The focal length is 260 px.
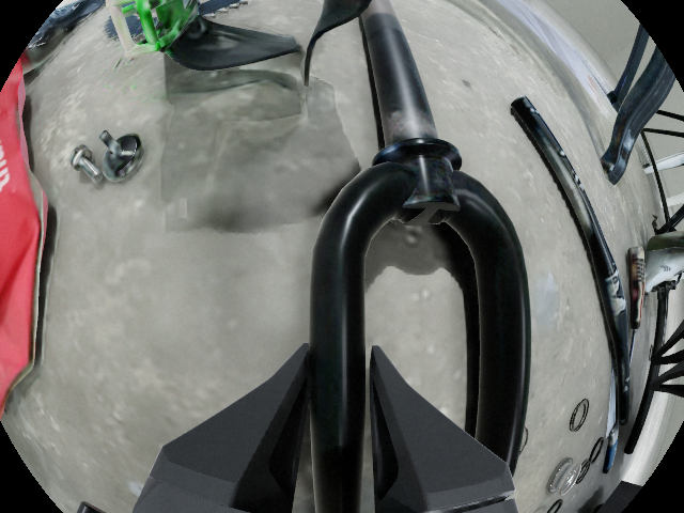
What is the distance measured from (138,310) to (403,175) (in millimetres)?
144

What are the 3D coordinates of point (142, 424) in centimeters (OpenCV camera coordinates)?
(-10.8, 9.1, 9.1)

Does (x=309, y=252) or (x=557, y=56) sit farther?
(x=557, y=56)

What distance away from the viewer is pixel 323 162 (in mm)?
140

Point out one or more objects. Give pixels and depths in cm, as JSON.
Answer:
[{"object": "low dark stand", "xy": [619, 159], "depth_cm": 22.2}, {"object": "black bicycle fork", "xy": [395, 186], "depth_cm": 10.2}, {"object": "screwdriver", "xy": [635, 284], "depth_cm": 20.8}, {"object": "long black tube", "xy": [530, 118], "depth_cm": 18.2}, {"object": "bicycle crankset", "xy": [241, 46], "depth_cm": 11.0}, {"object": "bolt", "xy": [81, 151], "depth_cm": 9.2}]

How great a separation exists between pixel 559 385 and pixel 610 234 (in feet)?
0.788

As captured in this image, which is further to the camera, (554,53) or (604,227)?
(554,53)

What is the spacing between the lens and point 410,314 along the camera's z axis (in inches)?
5.34

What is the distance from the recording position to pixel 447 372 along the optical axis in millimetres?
135

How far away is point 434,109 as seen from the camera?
16.9 cm

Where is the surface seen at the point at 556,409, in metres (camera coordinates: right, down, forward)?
(0.197, 0.141, 0.153)

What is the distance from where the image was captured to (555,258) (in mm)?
175

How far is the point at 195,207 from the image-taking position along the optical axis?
0.393 ft

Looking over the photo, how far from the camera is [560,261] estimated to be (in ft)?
0.581

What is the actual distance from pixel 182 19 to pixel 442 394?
0.865 feet

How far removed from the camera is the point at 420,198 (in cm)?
10.4

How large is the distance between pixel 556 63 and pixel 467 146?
51.8 centimetres

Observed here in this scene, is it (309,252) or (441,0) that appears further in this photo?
(441,0)
